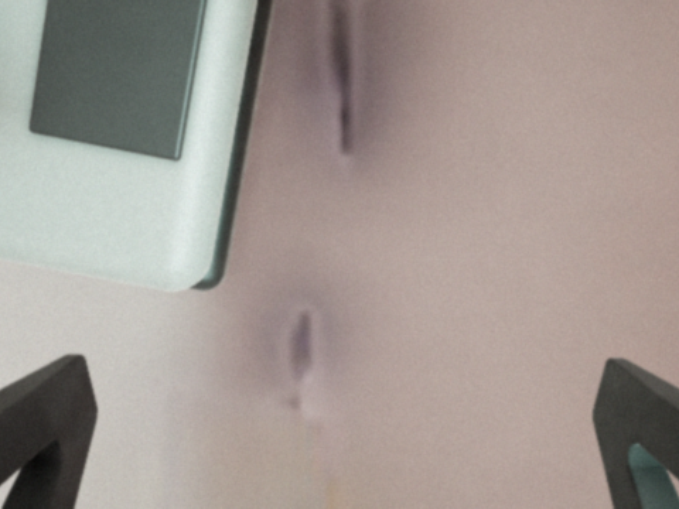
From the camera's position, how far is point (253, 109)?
76.2 cm

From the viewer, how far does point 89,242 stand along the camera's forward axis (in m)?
0.668

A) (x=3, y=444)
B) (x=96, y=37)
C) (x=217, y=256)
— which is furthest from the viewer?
(x=217, y=256)

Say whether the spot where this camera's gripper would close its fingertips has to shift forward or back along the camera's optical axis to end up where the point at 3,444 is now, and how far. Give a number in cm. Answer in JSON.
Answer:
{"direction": "back", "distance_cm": 2.9}

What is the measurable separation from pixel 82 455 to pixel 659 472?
0.095 metres

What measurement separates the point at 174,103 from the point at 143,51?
2.25 inches

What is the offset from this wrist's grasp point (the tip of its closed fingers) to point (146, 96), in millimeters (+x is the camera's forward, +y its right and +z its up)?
(529, -189, 176)

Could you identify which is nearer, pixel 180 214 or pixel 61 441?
pixel 61 441

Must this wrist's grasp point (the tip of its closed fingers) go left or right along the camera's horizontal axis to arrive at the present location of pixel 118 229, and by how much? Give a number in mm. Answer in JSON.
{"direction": "left", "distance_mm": 223}

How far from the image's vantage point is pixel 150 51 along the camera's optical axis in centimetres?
64.2

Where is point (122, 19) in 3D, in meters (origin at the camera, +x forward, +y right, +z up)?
(0.639, -0.208, 0.226)

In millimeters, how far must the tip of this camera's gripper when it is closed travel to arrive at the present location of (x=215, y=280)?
665

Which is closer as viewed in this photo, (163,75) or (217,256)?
(163,75)

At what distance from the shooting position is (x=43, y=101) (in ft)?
2.125

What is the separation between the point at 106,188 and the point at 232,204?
0.147 m

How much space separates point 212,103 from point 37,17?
0.185 metres

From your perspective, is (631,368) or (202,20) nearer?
(631,368)

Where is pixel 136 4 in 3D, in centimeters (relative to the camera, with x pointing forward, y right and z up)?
(63.8, -19.4, 23.9)

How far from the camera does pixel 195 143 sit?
66.0cm

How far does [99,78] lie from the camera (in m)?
0.645

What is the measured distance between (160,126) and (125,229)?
109mm

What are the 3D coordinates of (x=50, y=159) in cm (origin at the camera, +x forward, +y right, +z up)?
(66.0, -28.6, 9.4)

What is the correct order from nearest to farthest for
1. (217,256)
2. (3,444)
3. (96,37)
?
(3,444)
(96,37)
(217,256)

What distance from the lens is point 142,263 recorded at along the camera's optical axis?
2.200 ft

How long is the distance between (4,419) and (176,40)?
609mm

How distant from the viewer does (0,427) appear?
0.087 m

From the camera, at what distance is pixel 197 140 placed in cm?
66.0
